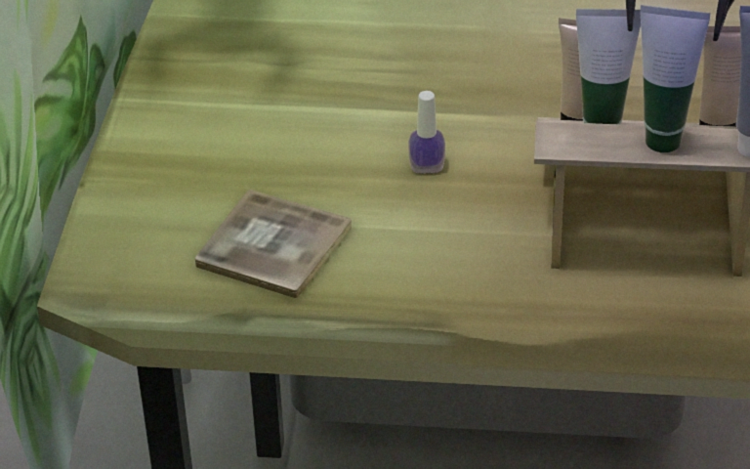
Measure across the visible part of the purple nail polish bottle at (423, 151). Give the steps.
Actual size ≈ 3.3 cm
Opposite edges: (408, 151), (445, 151)
Apparent size = 445 − 408 = 37 px
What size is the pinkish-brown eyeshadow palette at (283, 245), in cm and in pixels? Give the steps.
Actual size ≈ 10.1 cm
Opposite edges: (219, 225), (327, 259)
Apparent size = √((327 − 219)² + (259 − 225)²) = 113 px
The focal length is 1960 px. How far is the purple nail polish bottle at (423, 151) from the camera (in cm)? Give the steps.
Depth = focal length × actual size ÷ apparent size = 1960 × 3.3 ÷ 37 = 174.8 cm
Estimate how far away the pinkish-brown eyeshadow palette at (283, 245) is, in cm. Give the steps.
Depth = focal length × actual size ÷ apparent size = 1960 × 10.1 ÷ 113 = 175.2 cm
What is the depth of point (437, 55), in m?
1.88
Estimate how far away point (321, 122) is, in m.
1.80
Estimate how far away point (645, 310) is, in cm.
160.4
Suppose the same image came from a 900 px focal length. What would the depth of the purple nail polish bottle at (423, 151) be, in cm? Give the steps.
Depth = focal length × actual size ÷ apparent size = 900 × 3.3 ÷ 37 = 80.3 cm
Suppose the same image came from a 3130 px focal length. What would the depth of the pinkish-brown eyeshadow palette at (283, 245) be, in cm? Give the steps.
Depth = focal length × actual size ÷ apparent size = 3130 × 10.1 ÷ 113 = 279.8 cm
